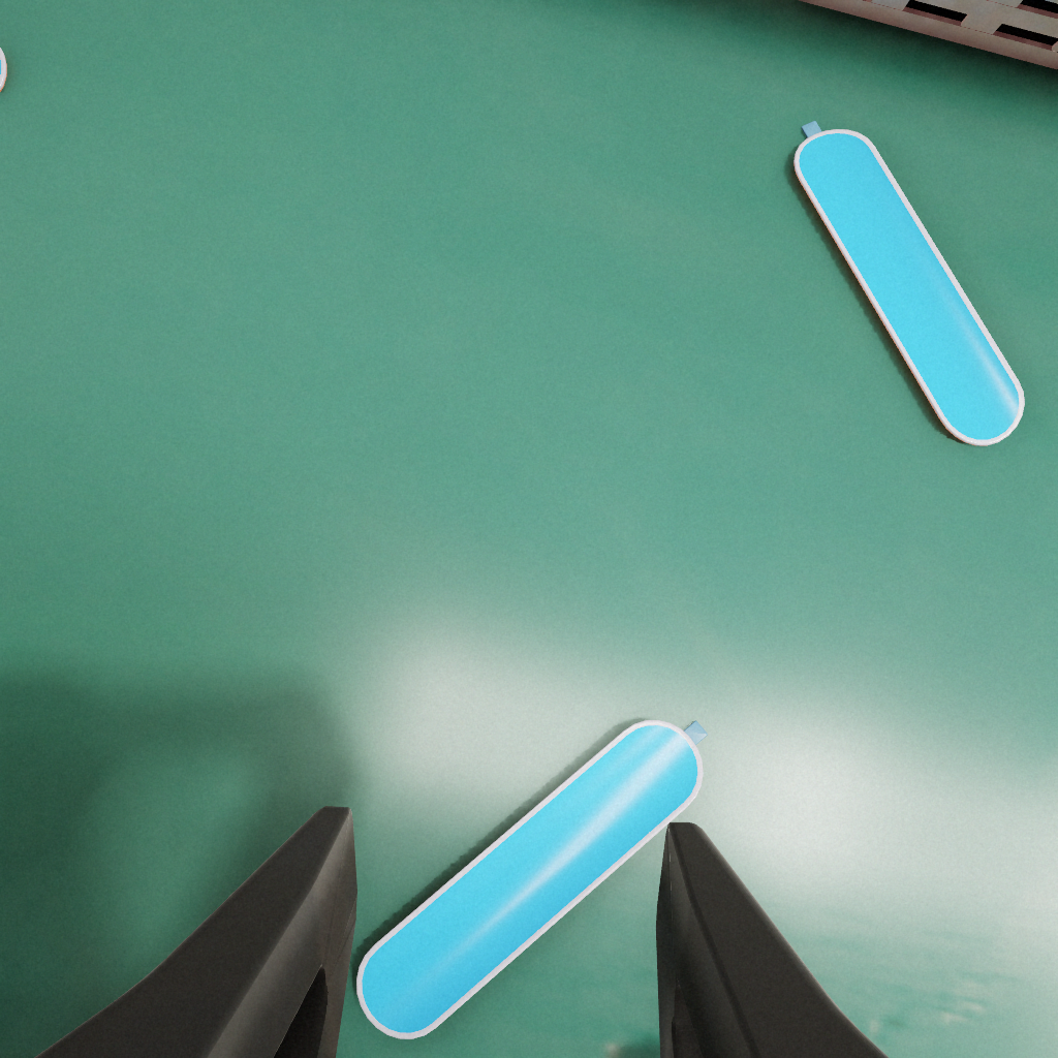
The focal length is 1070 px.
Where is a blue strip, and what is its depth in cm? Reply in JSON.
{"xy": [934, 358], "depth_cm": 17.5}
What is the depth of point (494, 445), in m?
0.175
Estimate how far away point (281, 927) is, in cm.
8.0
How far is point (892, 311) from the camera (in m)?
0.177
